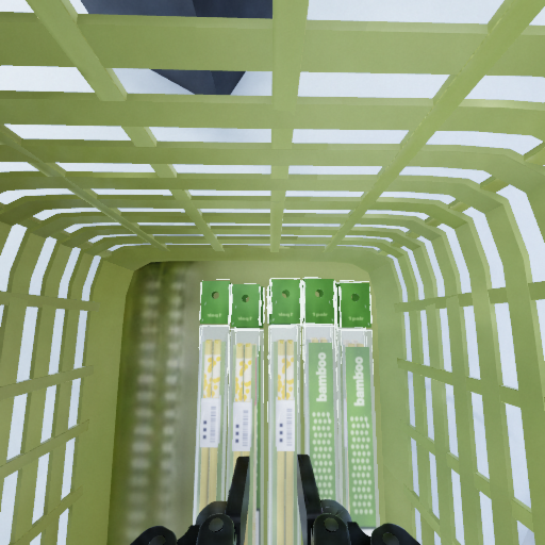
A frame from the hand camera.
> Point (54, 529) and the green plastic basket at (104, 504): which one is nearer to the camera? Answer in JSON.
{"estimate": "point (54, 529)"}
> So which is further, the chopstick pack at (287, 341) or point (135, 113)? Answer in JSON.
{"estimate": "chopstick pack at (287, 341)"}
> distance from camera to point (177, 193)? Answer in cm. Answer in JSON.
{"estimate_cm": 11.2}
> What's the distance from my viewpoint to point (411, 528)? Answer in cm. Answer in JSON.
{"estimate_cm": 16.6}
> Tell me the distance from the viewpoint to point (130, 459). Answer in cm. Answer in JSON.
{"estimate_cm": 19.9}
